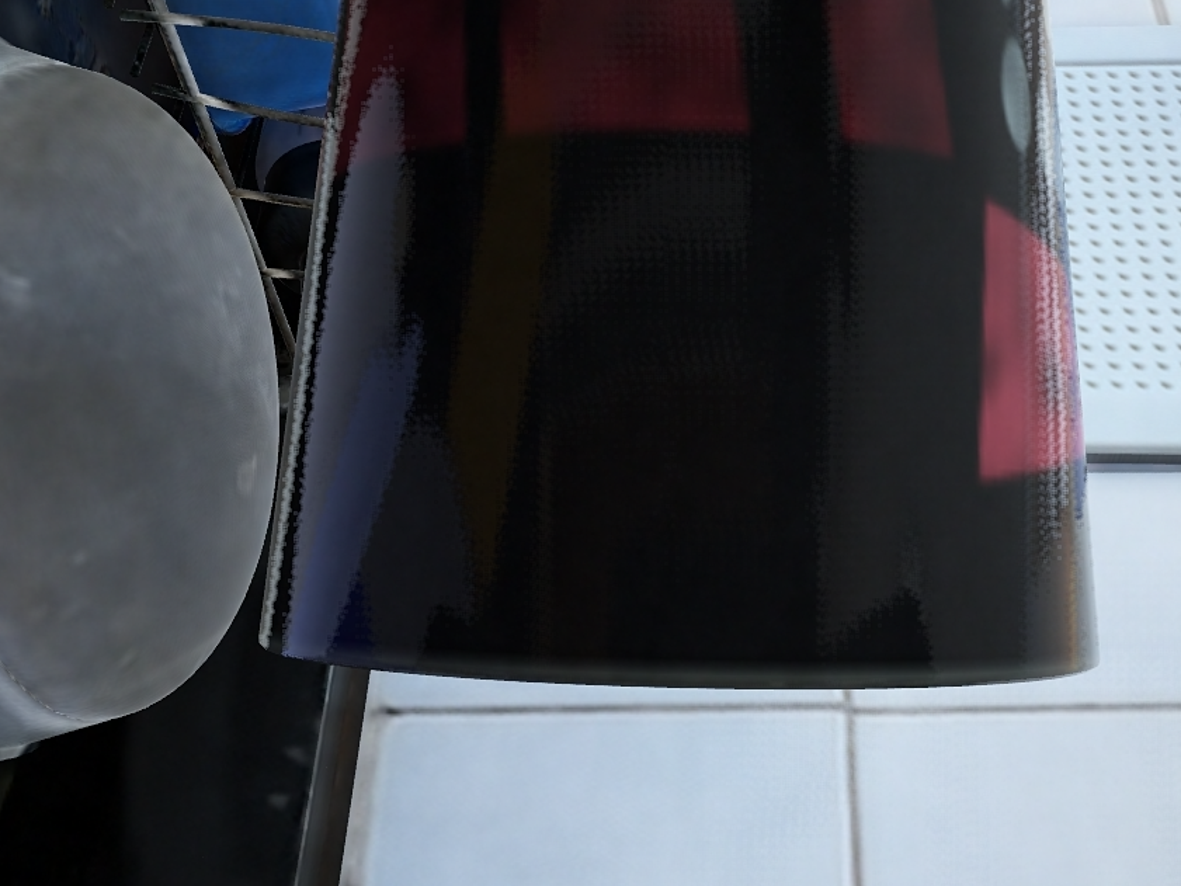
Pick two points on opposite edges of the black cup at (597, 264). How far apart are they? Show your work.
Real span ≈ 6.9 cm
Endpoints: (306, 264), (1070, 264)
Span in pixels = 1070 − 306 = 764 px
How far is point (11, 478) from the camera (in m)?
0.300
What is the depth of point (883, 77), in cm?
12.0
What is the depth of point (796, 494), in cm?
11.5
